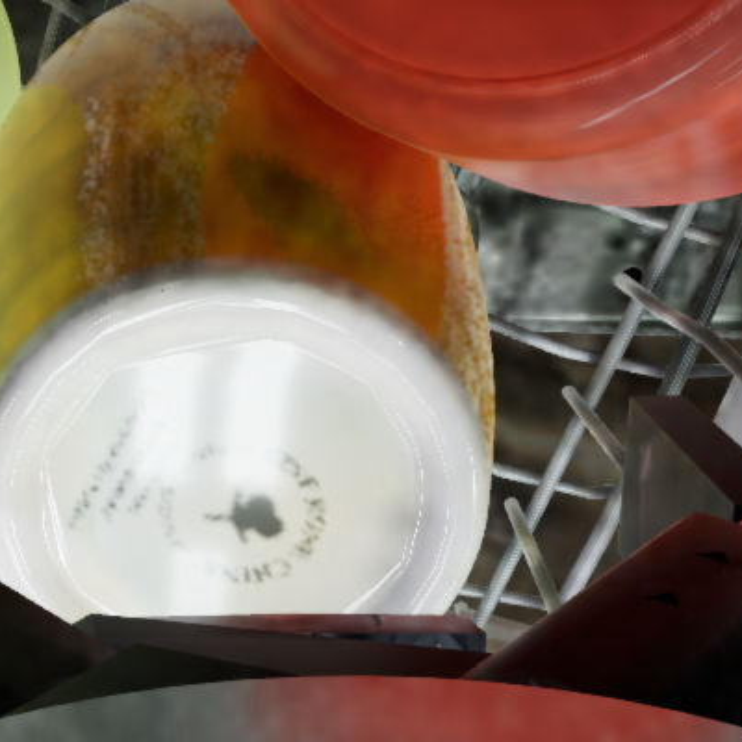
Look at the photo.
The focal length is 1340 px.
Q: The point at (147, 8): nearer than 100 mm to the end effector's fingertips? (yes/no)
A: yes
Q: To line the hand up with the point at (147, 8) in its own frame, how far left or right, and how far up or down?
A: 19 mm to the left / 55 mm up
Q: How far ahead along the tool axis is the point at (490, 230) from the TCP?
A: about 134 mm
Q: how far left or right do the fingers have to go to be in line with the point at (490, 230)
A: 54 mm to the right
